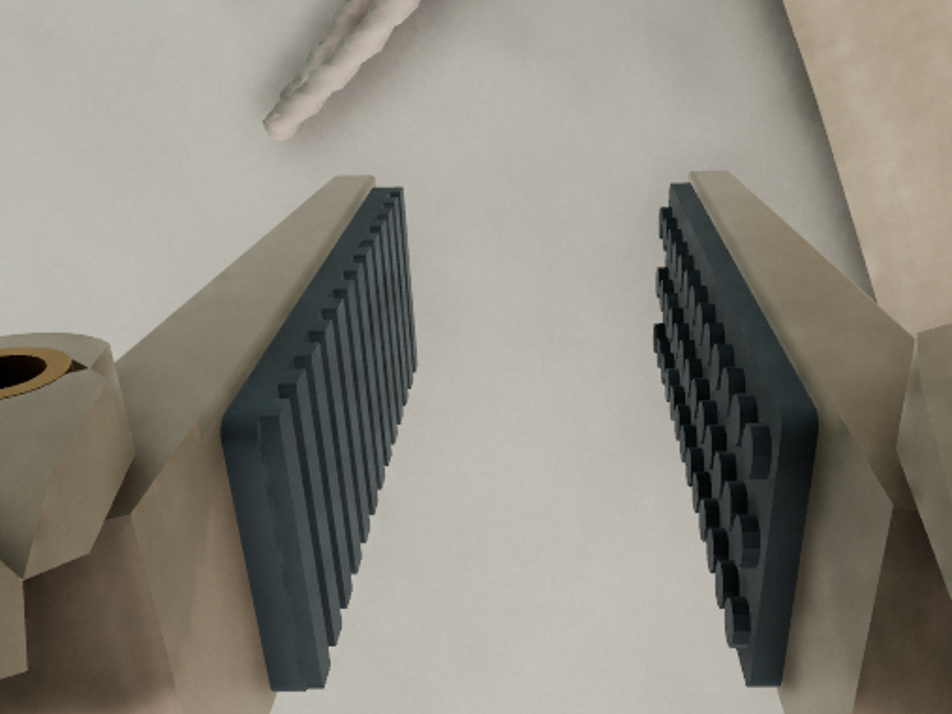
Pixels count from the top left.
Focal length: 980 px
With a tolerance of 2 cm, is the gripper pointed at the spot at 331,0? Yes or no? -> no
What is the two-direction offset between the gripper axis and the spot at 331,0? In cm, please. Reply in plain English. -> It's 3.0 cm left and 2.2 cm up in the gripper's frame.
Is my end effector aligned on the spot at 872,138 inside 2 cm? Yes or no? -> no
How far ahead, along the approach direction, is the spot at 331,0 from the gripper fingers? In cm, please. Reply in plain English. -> Approximately 5.9 cm.
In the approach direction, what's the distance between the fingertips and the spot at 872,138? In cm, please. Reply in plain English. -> 2.6 cm or so.
